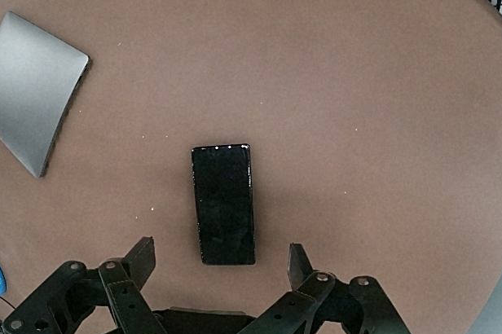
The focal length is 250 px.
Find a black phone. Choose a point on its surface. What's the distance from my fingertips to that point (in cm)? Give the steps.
Where the fingertips would meet: pixel (224, 250), depth ≈ 15.8 cm
Black phone: pixel (221, 215), depth ≈ 30.2 cm
Forward = object depth - fingertip depth = 30.2 - 15.8 = 14.4 cm
Right of the fingertips ≈ -0.9 cm
Down from the fingertips ≈ 0.3 cm
Distance = √(forward² + right² + down²) = √(14.4² + (-0.9)² + 0.3²) = 14.4 cm
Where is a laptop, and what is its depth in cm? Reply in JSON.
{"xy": [17, 96], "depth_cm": 29.4}
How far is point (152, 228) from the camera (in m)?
0.326
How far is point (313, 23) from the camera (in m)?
0.274
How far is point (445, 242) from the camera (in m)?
0.306
